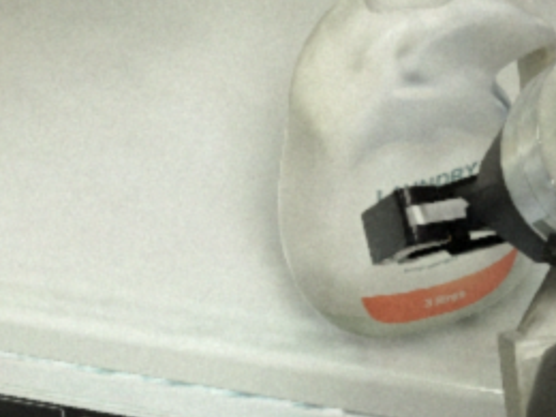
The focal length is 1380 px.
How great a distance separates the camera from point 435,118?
81.7cm

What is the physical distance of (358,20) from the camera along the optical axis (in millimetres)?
816

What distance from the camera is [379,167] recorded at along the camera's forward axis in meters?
0.83

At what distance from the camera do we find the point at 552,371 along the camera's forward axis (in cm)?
45.1

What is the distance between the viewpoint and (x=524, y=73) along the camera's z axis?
90.0 cm

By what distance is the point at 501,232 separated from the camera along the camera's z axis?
61.7cm

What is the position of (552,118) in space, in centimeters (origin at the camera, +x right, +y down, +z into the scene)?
(10.0, -3.3, 51.7)

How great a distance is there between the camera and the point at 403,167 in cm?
83.5

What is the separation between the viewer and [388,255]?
656mm

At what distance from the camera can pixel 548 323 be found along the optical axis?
56.0 centimetres

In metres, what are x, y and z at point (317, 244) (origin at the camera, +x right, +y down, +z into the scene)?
(0.024, 0.023, 0.874)
